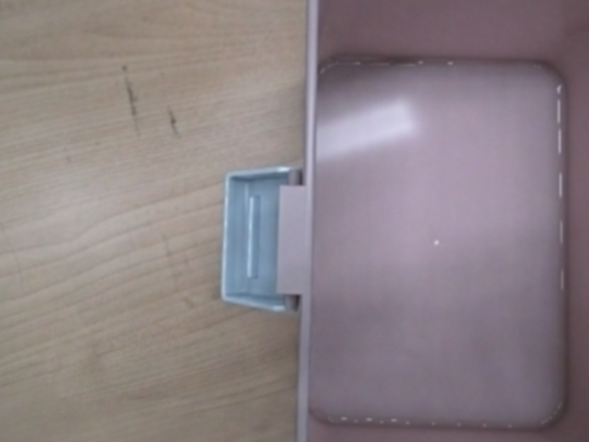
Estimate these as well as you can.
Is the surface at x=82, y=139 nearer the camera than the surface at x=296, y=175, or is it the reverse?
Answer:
the surface at x=296, y=175
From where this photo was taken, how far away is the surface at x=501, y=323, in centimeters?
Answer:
roughly 25.7 centimetres
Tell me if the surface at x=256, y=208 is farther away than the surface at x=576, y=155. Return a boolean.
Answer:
false
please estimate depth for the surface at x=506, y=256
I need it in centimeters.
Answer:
roughly 25.8 centimetres
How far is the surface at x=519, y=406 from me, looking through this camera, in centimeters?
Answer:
roughly 25.7 centimetres
